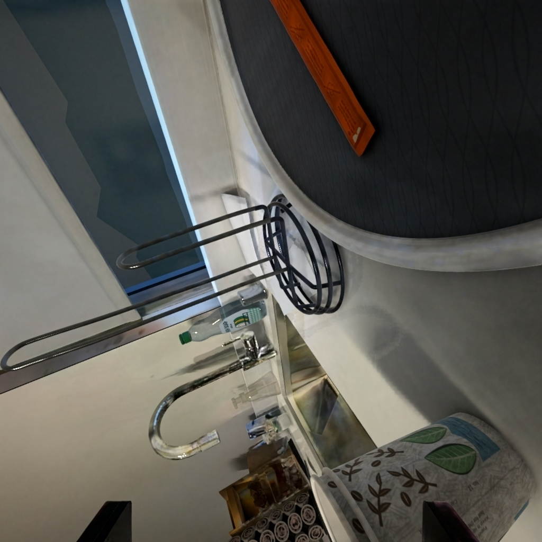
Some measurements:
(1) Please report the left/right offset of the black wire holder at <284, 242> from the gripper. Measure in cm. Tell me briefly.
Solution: Roughly 1.4 cm right.
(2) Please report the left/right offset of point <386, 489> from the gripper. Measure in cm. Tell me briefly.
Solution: Roughly 6.6 cm right.
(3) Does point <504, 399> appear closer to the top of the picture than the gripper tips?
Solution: Yes.
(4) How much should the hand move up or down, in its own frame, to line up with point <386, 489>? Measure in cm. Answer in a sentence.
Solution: Go 5.2 cm down.
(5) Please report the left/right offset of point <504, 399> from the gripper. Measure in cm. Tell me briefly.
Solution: Roughly 14.5 cm right.
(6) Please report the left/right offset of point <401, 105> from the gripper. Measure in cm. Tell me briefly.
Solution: Roughly 6.7 cm right.
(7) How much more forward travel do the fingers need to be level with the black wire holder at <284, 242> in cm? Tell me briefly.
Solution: About 23.0 cm.
